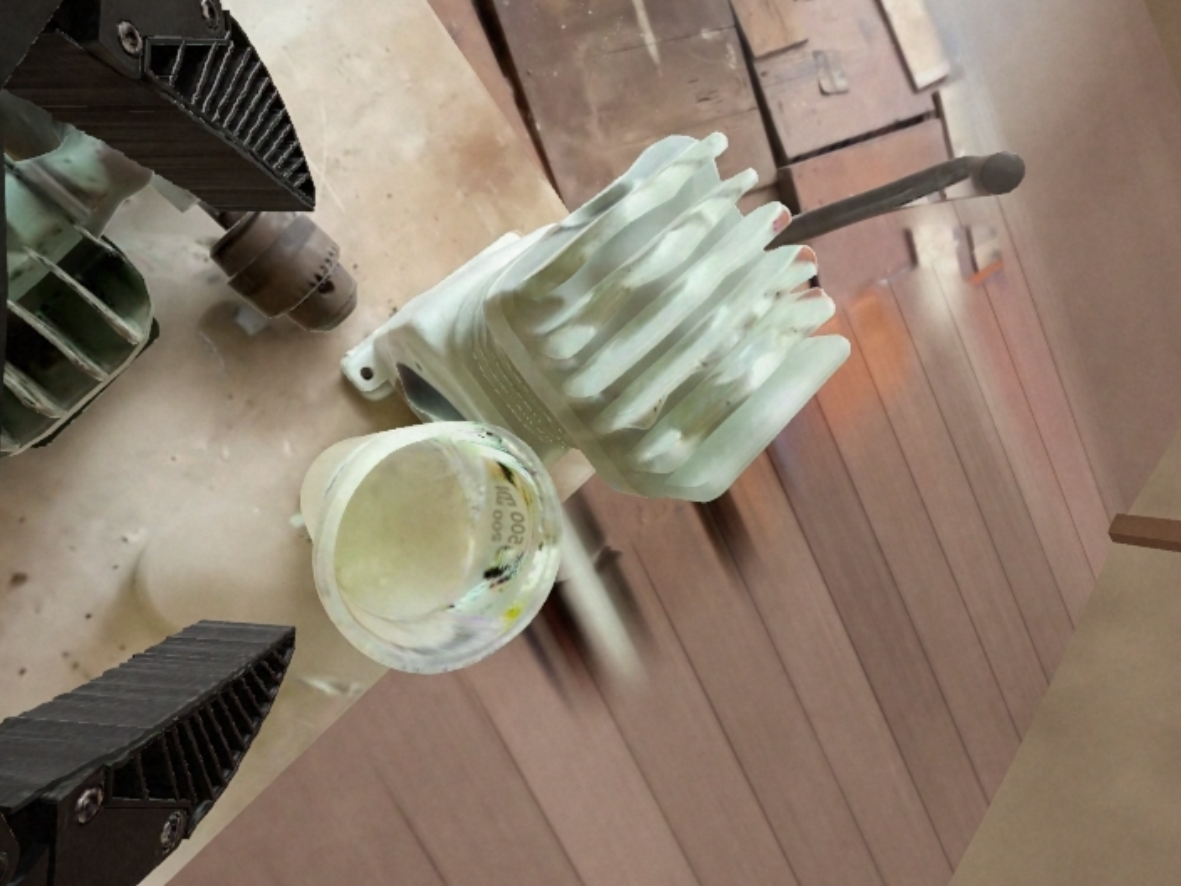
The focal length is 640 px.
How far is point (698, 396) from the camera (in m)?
0.213
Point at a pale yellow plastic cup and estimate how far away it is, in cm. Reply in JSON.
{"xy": [391, 542], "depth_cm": 27.7}
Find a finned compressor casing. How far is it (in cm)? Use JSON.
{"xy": [567, 331], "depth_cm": 18.2}
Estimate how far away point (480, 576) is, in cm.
29.5
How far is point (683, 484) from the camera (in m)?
0.207
